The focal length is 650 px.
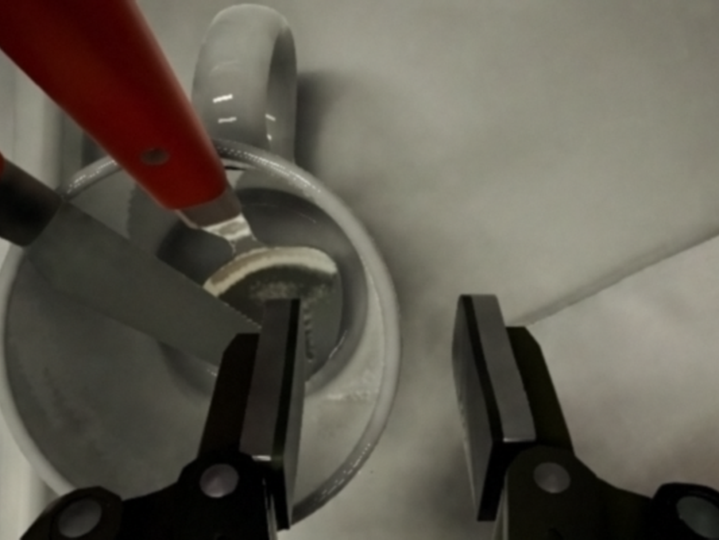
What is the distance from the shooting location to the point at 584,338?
22.0 cm

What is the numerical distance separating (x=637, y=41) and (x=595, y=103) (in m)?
0.024

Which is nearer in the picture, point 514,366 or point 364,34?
point 514,366

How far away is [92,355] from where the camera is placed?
0.165m

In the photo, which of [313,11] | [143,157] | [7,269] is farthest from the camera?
[313,11]

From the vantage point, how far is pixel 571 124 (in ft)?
0.719

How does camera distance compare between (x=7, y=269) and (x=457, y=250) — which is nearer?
(x=7, y=269)

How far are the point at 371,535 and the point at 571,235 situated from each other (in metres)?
0.125

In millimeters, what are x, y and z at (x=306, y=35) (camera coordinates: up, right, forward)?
(78, -17, 216)

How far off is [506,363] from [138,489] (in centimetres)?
8.6

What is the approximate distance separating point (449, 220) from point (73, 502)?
15.7cm

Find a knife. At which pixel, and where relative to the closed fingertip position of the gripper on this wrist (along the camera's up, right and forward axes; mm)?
(89, 266), offset (11, -60, 2)

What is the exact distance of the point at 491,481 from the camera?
0.340 feet

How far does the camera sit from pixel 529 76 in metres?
0.218

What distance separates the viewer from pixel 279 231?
21.4 cm

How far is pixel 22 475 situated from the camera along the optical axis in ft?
0.656

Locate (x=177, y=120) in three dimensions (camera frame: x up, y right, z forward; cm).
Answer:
(2.2, -2.7, 9.8)

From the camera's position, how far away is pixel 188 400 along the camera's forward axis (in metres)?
0.200
